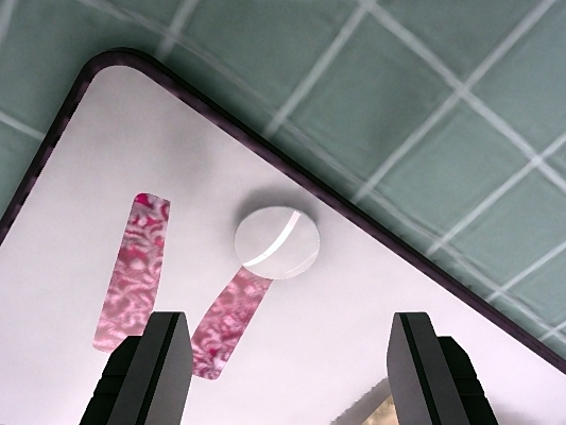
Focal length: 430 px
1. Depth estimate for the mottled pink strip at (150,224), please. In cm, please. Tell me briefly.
Estimated at 15.1 centimetres.
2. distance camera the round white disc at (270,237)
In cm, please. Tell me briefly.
It's 13.8 centimetres away.
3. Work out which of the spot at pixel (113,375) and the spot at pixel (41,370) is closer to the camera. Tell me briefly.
Looks like the spot at pixel (113,375).
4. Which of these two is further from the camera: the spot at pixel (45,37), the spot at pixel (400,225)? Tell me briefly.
The spot at pixel (400,225) sits farther back.
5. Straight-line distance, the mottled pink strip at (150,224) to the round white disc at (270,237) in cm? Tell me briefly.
I'd say 4.4 centimetres.
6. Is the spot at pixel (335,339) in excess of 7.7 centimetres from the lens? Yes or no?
yes
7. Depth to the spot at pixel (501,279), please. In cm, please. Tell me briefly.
Close to 17.2 centimetres.
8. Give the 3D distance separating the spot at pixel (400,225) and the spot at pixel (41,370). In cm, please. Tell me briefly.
Around 17.0 centimetres.
